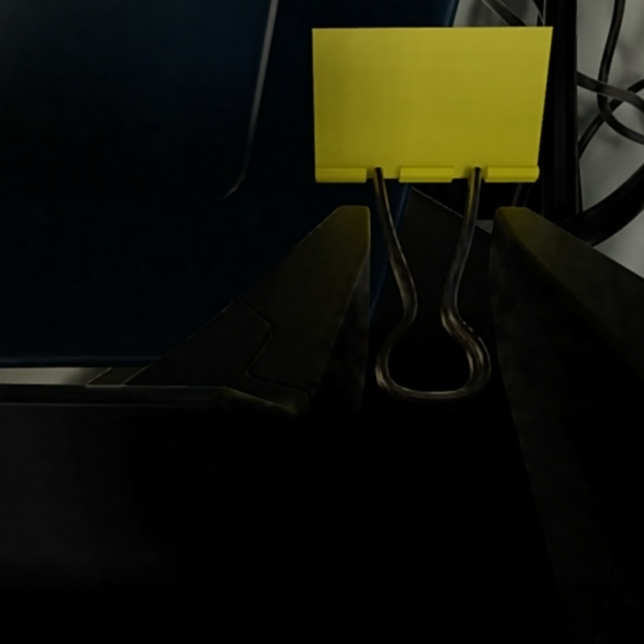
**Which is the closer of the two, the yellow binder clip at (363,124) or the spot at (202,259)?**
yellow binder clip at (363,124)

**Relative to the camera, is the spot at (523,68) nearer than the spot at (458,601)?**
yes

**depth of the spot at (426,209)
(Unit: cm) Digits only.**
25.0

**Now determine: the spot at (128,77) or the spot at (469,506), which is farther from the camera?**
spot at (128,77)

